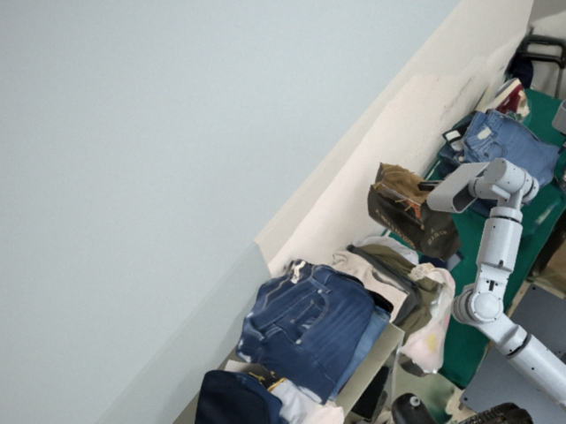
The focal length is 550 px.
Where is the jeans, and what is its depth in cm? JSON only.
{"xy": [308, 320], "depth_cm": 126.9}
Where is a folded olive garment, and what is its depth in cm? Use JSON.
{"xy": [423, 291], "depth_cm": 159.0}
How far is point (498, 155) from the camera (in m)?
1.787
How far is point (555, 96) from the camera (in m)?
2.277
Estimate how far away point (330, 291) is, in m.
1.309
